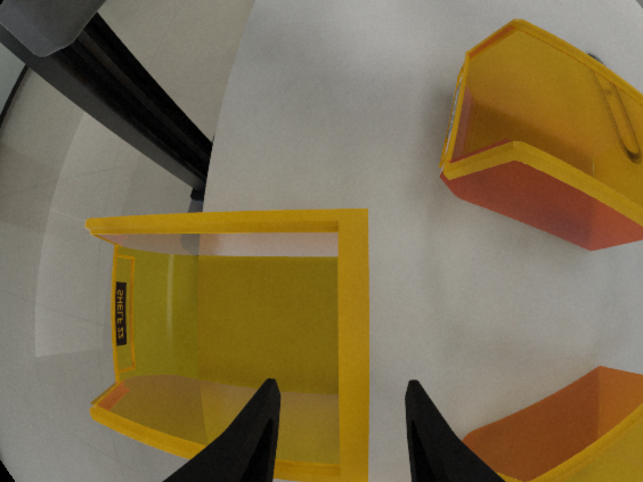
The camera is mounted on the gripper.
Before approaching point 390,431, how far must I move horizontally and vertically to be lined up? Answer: 1.6 inches to the right, 6.8 inches down
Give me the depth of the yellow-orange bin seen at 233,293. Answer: 10.1 inches
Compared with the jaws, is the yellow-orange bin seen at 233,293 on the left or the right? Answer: left
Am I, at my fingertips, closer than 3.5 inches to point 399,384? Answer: no
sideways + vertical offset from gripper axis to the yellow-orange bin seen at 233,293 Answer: 4.3 inches to the left, 2.7 inches down
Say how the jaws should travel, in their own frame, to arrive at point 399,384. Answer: 1.9 inches to the right, 5.3 inches down, 3.4 inches forward
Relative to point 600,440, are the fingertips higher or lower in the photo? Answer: higher
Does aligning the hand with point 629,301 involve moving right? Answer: yes
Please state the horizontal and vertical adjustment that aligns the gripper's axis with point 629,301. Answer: 14.3 inches to the right, 3.5 inches down
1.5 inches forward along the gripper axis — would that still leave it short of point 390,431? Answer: yes
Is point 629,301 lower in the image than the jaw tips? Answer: no
